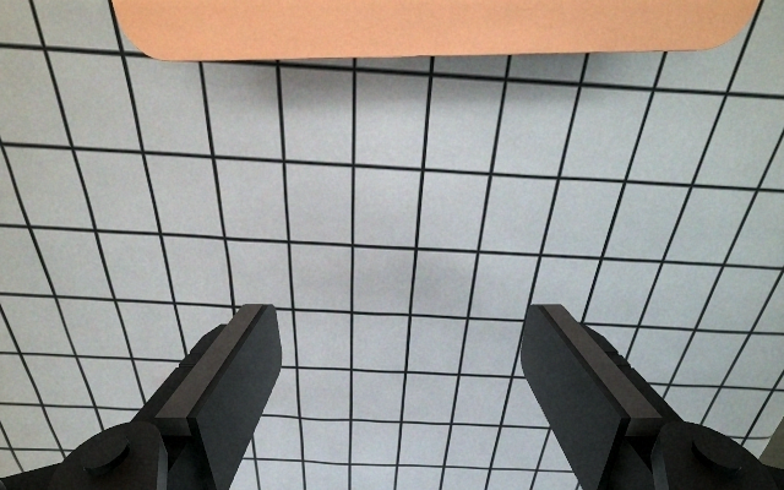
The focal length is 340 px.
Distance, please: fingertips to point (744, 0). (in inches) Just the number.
5.9
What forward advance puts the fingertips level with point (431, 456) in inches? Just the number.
4.4
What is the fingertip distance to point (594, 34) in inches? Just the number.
4.5
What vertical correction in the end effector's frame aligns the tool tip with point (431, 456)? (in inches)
down by 7.9
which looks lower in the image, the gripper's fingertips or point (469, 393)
point (469, 393)
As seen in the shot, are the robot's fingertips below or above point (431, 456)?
above
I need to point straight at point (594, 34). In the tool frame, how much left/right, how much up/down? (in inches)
right by 2.5 / up by 3.1
